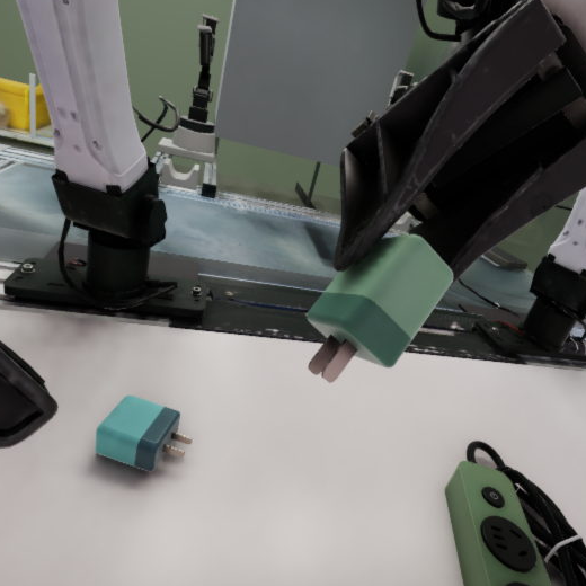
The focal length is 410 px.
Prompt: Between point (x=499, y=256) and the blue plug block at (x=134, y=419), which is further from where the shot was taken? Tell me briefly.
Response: My answer is point (x=499, y=256).

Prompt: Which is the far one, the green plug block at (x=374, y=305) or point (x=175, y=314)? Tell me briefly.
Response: It would be point (x=175, y=314).

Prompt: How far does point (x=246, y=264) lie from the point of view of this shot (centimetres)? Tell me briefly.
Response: Looks like 64.4 centimetres.

